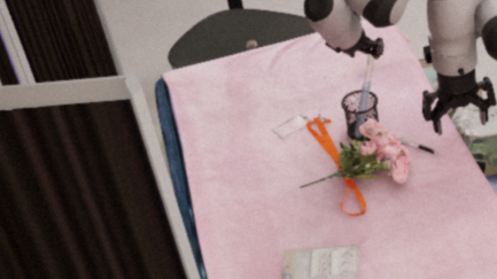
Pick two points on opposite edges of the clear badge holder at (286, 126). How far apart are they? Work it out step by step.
Real size ~ 9.4 cm
Edge pixels: (276, 134), (307, 117)
Size in the image = sqrt((307 - 276)**2 + (134 - 117)**2) = 35 px
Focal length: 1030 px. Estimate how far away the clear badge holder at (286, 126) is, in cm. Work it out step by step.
Depth = focal length * real size / size in the image = 1030 * 9.4 / 35 = 276.6 cm
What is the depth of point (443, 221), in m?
2.31
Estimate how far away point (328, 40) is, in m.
2.25
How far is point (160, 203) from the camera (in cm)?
123.4
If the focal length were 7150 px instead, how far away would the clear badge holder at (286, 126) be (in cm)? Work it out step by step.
Depth = focal length * real size / size in the image = 7150 * 9.4 / 35 = 1920.3 cm
